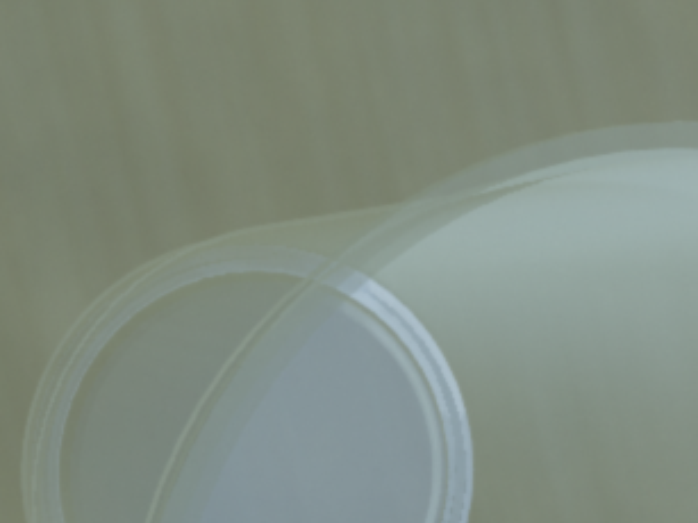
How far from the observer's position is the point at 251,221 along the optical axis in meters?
0.282

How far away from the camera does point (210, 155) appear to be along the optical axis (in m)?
0.279

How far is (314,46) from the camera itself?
28.3cm

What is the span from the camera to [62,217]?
0.892 ft

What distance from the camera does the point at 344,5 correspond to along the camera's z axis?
0.284m

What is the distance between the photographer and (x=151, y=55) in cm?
27.5

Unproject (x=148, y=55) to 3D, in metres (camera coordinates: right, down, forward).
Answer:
(-0.031, -0.032, 0.275)

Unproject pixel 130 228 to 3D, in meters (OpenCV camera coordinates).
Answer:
(-0.034, -0.005, 0.275)

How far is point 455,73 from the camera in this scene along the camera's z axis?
291 millimetres

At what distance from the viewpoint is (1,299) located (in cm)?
27.0

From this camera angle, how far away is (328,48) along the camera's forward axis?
284 millimetres

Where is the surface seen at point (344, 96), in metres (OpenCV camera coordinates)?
(-0.001, -0.026, 0.285)
